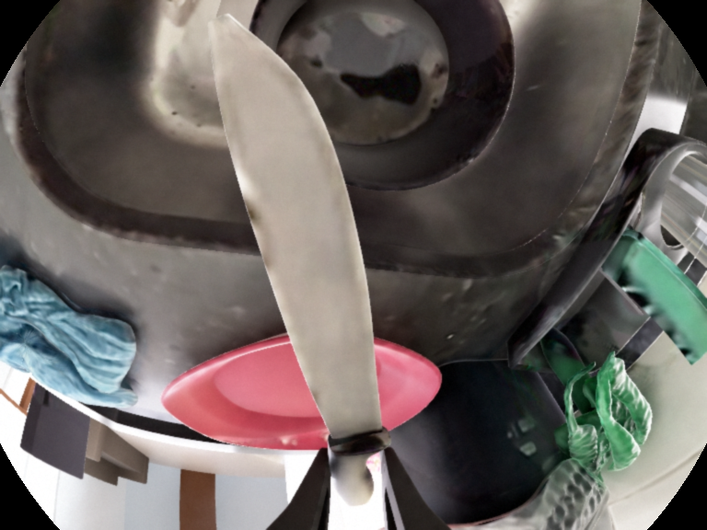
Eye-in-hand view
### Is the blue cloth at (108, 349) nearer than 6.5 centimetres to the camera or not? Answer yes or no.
no

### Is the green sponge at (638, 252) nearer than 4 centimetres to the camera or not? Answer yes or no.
no

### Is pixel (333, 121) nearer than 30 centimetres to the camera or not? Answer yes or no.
yes

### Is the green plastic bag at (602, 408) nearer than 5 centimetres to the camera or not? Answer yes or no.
no

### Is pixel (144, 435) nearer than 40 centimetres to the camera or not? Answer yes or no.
yes

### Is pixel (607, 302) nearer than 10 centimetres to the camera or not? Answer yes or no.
no

